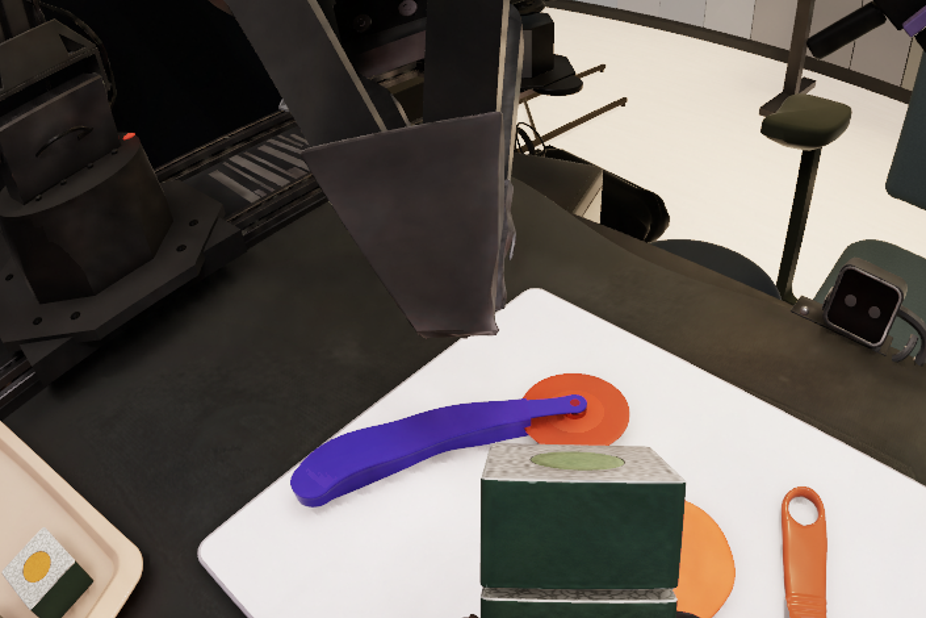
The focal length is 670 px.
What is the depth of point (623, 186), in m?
1.763
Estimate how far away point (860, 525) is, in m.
0.312
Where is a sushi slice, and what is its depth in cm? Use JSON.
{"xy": [66, 583], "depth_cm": 25.9}
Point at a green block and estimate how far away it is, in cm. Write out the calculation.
Pixel: (617, 504)
Endpoints: (480, 515), (684, 519)
Apparent size = sqrt((684 - 480)**2 + (519 - 515)**2) = 204 px
Actual size ~ 3.6 cm
Distance from the camera = focal length * actual size / apparent size = 670 * 3.6 / 204 = 11.8 cm
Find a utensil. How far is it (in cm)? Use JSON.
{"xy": [334, 464], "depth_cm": 32.3}
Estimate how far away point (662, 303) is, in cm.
44.9
